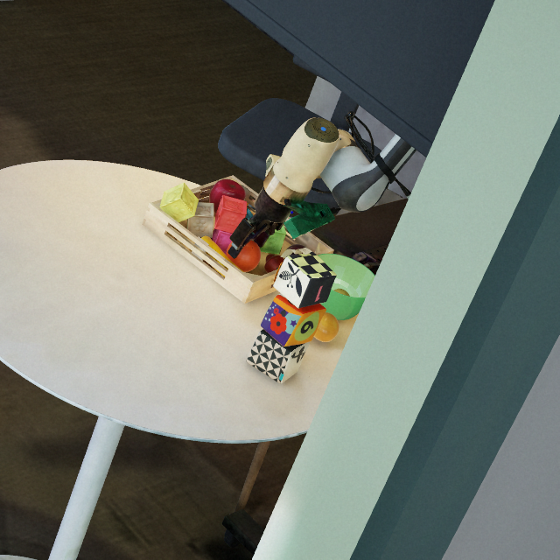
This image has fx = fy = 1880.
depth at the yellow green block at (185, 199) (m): 3.90
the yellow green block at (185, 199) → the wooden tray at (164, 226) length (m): 0.07
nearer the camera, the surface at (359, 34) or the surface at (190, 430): surface at (359, 34)
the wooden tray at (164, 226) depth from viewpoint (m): 3.91
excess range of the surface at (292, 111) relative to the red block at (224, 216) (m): 1.68
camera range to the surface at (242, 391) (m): 3.58
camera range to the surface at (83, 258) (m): 3.77
